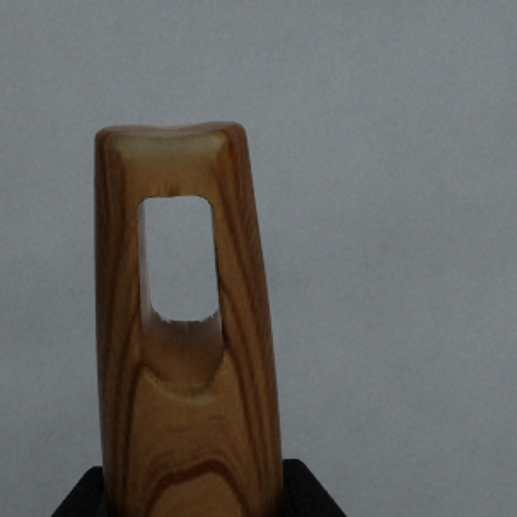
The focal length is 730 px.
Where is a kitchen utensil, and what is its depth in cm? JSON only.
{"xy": [224, 454], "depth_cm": 8.6}
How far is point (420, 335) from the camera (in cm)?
23.2
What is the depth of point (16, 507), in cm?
21.8
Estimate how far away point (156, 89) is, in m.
0.20
